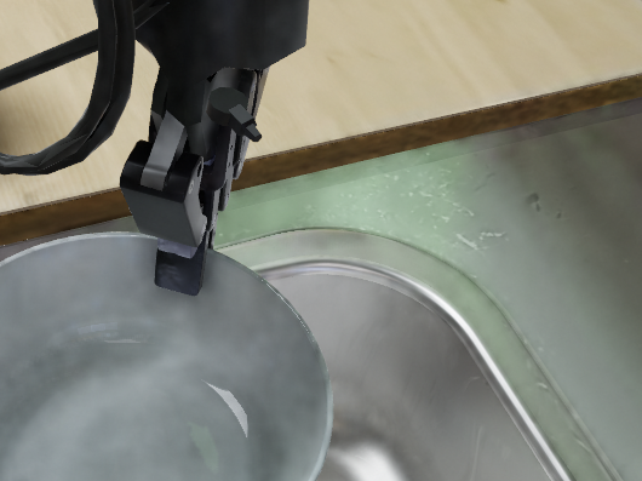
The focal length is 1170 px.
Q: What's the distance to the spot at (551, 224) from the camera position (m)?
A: 0.735 metres
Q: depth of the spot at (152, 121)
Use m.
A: 0.483 metres
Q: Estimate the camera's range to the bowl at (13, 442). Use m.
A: 0.523 metres
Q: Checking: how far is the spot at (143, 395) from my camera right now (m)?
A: 0.549 metres
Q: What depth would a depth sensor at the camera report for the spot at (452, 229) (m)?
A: 0.723 metres
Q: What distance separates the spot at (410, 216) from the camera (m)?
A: 0.726 metres
